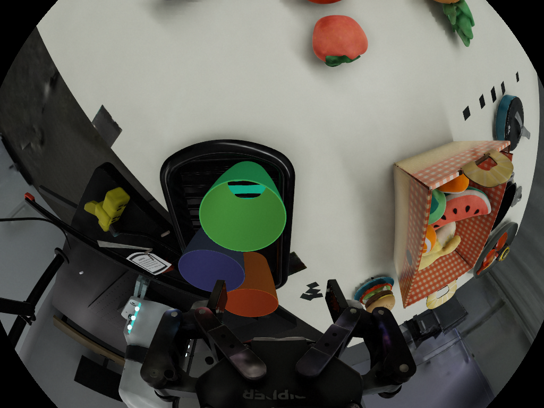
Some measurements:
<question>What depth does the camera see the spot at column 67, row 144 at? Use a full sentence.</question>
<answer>The range from the camera to the spot at column 67, row 144 is 0.840 meters.</answer>
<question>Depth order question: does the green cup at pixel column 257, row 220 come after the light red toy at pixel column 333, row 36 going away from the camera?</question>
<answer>Yep</answer>
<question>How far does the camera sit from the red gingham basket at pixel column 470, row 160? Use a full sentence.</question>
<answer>By my estimate, the red gingham basket at pixel column 470, row 160 is 0.142 meters from the camera.</answer>
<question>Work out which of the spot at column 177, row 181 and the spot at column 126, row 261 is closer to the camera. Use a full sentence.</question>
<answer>In the depth comparison of the spot at column 177, row 181 and the spot at column 126, row 261, the closer one is the spot at column 177, row 181.</answer>
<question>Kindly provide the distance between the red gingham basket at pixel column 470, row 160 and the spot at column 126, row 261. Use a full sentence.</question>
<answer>The estimated distance from the spot at column 126, row 261 to the red gingham basket at pixel column 470, row 160 is 0.551 meters.</answer>
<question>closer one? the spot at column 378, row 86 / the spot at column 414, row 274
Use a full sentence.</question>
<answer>Out of the spot at column 378, row 86 and the spot at column 414, row 274, closest to the camera is the spot at column 378, row 86.</answer>
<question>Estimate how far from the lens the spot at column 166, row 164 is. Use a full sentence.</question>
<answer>The z-distance from the camera to the spot at column 166, row 164 is 0.197 meters.</answer>
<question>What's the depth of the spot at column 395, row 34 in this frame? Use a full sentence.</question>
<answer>In camera coordinates, the spot at column 395, row 34 has a depth of 0.149 meters.</answer>
